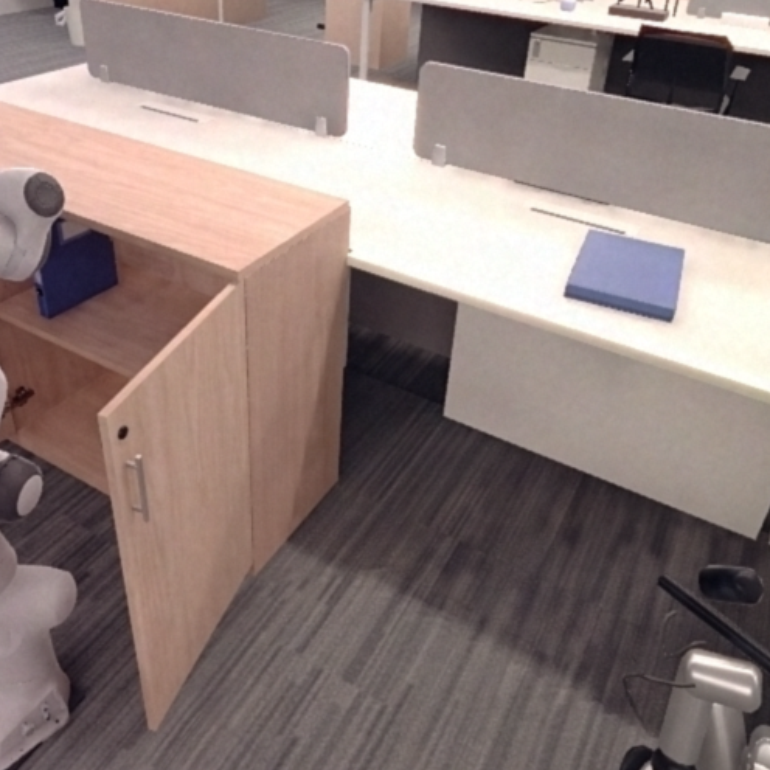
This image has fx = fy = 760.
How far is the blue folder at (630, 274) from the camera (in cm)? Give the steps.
Actual span ≈ 23.1 cm
Opposite edges: (576, 261), (679, 286)
Span in the image = sqrt((679 - 576)^2 + (286 - 261)^2) = 106 px
Depth = focal length * actual span / span in the image = 760 * 23.1 / 106 = 165.6 cm
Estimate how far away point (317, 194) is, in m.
1.783
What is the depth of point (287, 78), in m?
2.524
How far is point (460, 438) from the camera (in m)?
2.398
